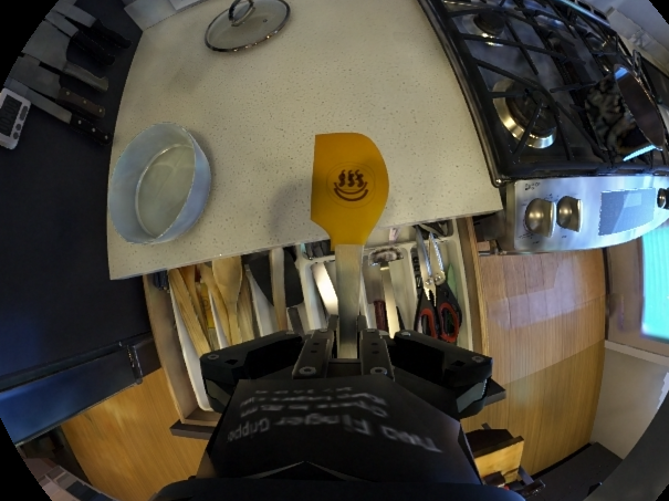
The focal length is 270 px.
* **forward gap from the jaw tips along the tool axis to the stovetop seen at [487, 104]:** 6 inches
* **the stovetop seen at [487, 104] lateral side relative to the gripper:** right
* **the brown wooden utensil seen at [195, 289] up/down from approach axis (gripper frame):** down: 1 inch
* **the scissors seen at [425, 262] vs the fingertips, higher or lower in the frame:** higher
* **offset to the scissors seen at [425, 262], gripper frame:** right: 5 inches / up: 1 inch / forward: 10 inches
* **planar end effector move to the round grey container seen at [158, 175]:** left: 12 inches / up: 7 inches
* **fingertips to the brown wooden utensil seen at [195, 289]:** 15 inches
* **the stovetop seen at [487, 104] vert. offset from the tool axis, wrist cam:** up: 10 inches
